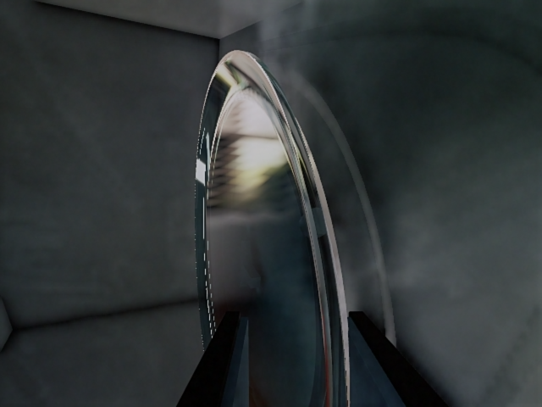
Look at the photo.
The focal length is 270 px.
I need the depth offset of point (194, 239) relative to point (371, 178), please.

Approx. 222 mm

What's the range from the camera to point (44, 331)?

Approx. 265 mm

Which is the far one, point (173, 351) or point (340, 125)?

Point (173, 351)

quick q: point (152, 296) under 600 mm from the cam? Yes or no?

Yes

